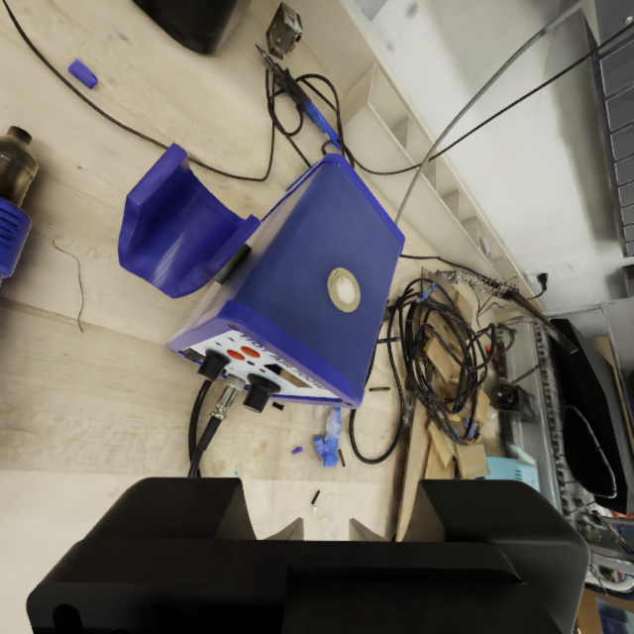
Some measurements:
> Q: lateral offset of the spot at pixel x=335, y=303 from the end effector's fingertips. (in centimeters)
Right: 0.5cm
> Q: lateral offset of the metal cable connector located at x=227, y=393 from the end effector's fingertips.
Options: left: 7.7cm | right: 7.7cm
left: 7.7cm
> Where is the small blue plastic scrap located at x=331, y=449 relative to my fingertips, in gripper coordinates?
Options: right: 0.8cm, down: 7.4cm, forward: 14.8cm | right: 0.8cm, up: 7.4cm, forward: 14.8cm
right: 0.8cm, down: 7.4cm, forward: 14.8cm
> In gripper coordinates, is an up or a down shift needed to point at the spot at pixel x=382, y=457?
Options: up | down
down
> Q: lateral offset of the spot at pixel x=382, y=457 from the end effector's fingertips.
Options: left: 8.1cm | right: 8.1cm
right: 8.1cm
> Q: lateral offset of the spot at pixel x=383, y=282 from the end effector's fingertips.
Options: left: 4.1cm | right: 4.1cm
right: 4.1cm
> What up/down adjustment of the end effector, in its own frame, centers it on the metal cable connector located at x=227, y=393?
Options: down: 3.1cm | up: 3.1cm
up: 3.1cm
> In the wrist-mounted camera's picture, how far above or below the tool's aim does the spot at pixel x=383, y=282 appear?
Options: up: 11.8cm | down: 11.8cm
up: 11.8cm
